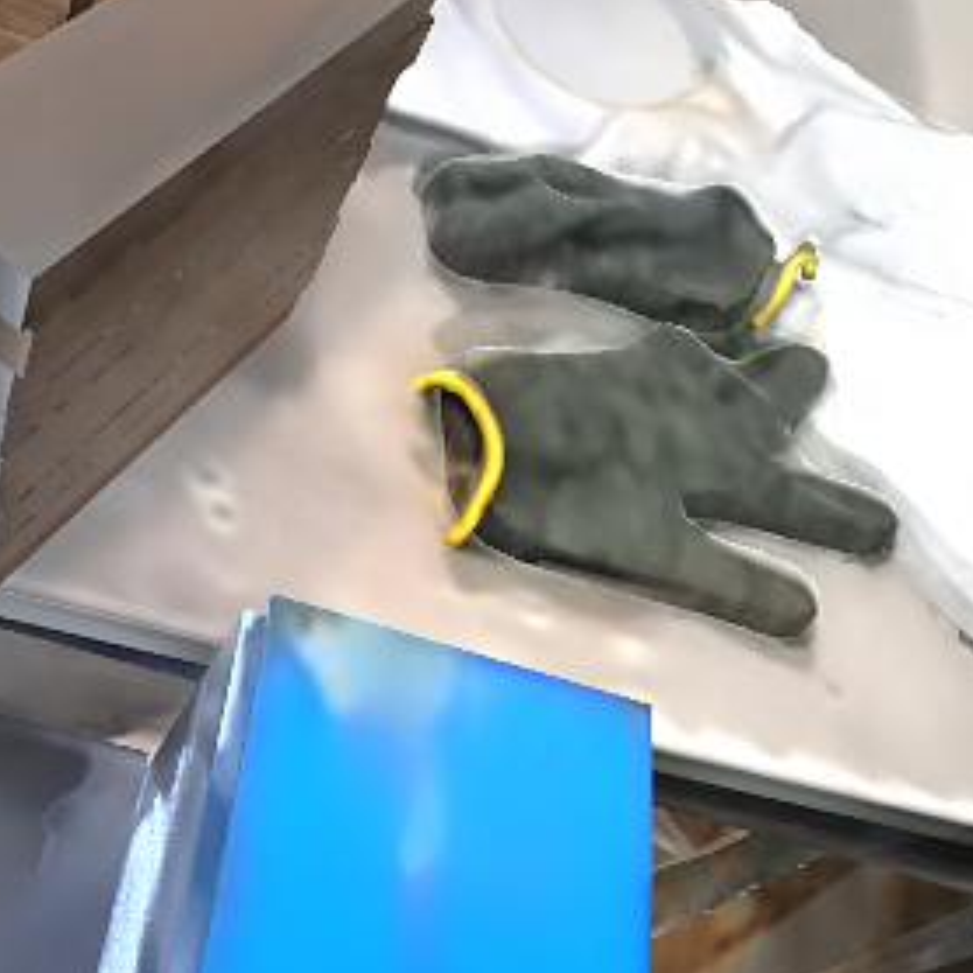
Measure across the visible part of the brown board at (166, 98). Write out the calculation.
Actual size ≈ 4.9 cm
Endpoints: (94, 5), (223, 171)
Size in pixels = √((223 - 94)² + (171 - 5)²) = 210 px
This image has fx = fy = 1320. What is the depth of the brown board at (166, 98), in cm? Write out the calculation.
Distance from the camera = focal length · actual size / size in pixels = 1320 · 4.9 / 210 = 30.8 cm
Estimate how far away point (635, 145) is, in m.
0.607
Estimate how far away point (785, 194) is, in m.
0.638
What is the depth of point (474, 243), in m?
0.532
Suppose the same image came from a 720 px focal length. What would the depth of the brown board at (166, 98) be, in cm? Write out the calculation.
Distance from the camera = focal length · actual size / size in pixels = 720 · 4.9 / 210 = 16.8 cm
